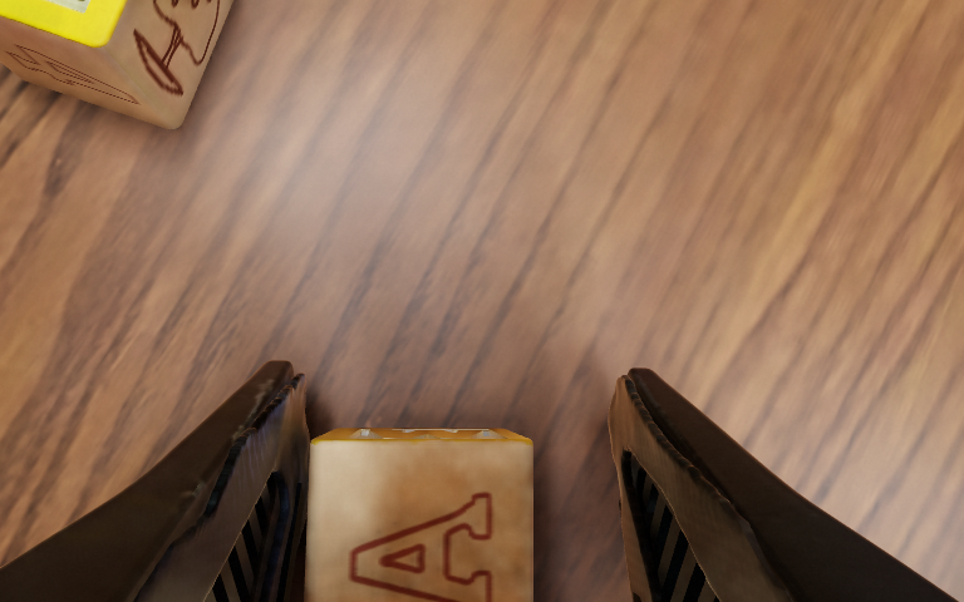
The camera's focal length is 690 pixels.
### Give the lateral move that would center the gripper on pixel (626, 326). Reply in plain English.
Taken left-right from the claw, pixel (626, 326) is located 3.0 centimetres to the right.

### Q: how far are the fingertips from pixel (953, 390)? Reply in plain English.
The gap from the gripper tips to pixel (953, 390) is around 9.6 centimetres.

### For pixel (728, 123), what's the left/right correction for the gripper? Reply in plain English.
Lining my fingers up with pixel (728, 123) takes a sideways move of 5.2 centimetres to the right.

